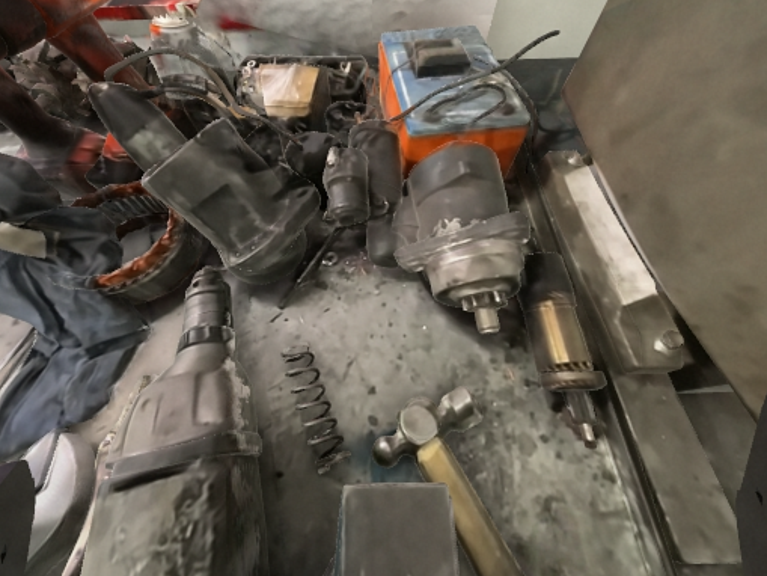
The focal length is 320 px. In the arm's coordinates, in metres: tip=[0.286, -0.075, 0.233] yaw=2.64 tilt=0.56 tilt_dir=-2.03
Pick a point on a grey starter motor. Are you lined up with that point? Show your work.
Grey starter motor: at (464, 261)
Going straight down, the gripper lands at: (381, 441)
Gap right in the picture ≈ 0.069 m
Gap up in the picture ≈ 0.123 m
Picture right, in the arm's axes = (cos(yaw), sin(yaw)) = (cos(2.64), sin(2.64)) = (-0.877, 0.481)
Picture up, in the arm's axes = (-sin(yaw), cos(yaw)) = (-0.481, -0.877)
Move = gap right × picture right + gap up × picture up = 0.069 × (-0.877, 0.481) + 0.123 × (-0.481, -0.877) = (-0.120, -0.075) m
New position = tip + move = (0.286, -0.075) + (-0.120, -0.075) = (0.166, -0.150) m
Distance to move = √((-0.120)² + (-0.075)²) = 0.142 m
Lined up (within 0.02 m)? 0.142 ≥ 0.02, so no
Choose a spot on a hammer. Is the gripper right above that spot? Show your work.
Hammer: at (501, 569)
Going straight down, the gripper lands at: (381, 441)
Gap right in the picture ≈ 0.075 m
Gap up in the picture ≈ -0.071 m
Picture right, in the arm's axes = (cos(yaw), sin(yaw)) = (cos(2.64), sin(2.64)) = (-0.877, 0.481)
Picture up, in the arm's axes = (-sin(yaw), cos(yaw)) = (-0.481, -0.877)
Move = gap right × picture right + gap up × picture up = 0.075 × (-0.877, 0.481) + (-0.071) × (-0.481, -0.877) = (-0.032, 0.098) m
New position = tip + move = (0.286, -0.075) + (-0.032, 0.098) = (0.254, 0.023) m
Distance to move = √((-0.032)² + 0.098²) = 0.103 m
Lined up (within 0.02 m)? 0.103 ≥ 0.02, so no
